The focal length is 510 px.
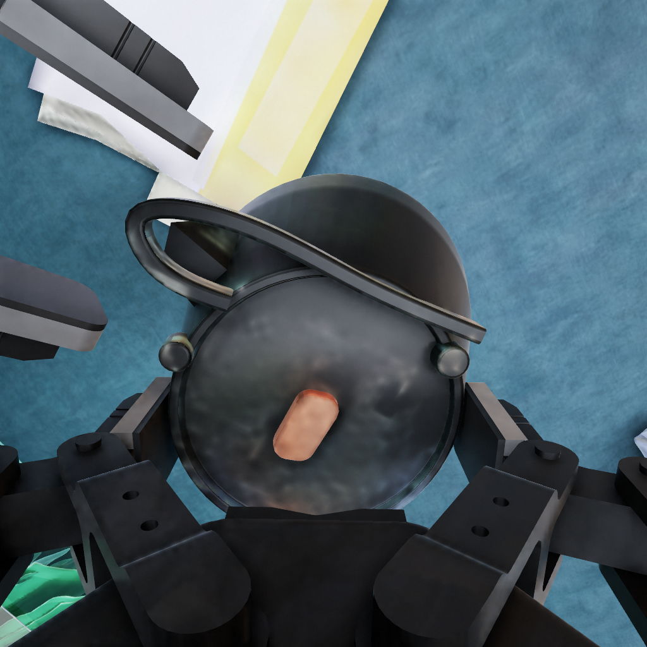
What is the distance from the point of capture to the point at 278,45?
0.28 metres

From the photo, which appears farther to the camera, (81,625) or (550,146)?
(550,146)

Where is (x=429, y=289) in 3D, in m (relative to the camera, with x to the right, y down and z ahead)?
(0.028, -0.009, 0.136)

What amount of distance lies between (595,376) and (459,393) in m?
0.28

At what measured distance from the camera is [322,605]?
6.8 cm

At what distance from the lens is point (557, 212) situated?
1.096 feet

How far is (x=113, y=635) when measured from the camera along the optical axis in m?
0.06

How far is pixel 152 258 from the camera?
0.11m

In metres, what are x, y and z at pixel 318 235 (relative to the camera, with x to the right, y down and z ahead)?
(-0.001, -0.023, 0.134)

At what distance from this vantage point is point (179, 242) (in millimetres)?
131

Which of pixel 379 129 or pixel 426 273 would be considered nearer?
pixel 426 273

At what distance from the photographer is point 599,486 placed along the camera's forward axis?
0.10 meters

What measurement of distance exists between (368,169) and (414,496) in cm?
22.3

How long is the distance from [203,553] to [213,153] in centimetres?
26.7

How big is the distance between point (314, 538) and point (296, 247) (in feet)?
0.20

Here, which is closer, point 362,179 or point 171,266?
point 171,266

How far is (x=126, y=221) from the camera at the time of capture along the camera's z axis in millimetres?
111

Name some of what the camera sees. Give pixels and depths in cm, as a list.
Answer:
- green sachet [54,575]: 30.1 cm
- black cylinder [305,386]: 13.4 cm
